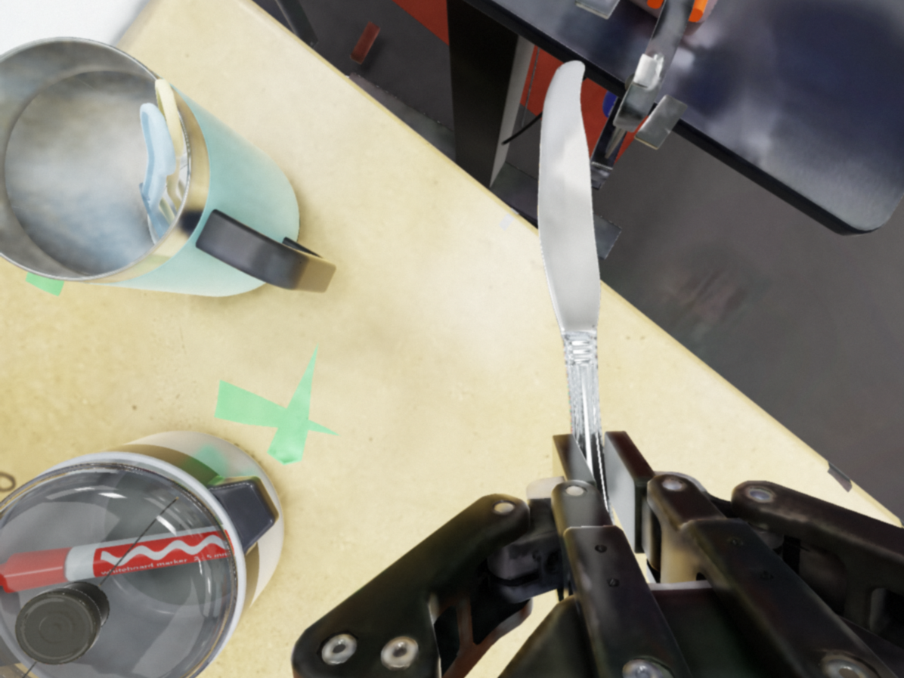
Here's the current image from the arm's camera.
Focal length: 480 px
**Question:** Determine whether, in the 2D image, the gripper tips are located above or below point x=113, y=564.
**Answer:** Above

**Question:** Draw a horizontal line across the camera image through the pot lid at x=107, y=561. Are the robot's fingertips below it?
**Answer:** No

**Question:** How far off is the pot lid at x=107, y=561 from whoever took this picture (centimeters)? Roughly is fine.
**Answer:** 21 centimetres

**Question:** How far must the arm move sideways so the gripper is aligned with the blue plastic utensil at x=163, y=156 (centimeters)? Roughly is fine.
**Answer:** 14 centimetres to the left

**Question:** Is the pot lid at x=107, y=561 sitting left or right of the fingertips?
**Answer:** Left

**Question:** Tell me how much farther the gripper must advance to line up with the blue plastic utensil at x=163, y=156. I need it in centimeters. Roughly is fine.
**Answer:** 1 centimetre

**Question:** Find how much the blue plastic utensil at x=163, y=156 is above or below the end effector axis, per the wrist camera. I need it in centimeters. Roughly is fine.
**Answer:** 10 centimetres up

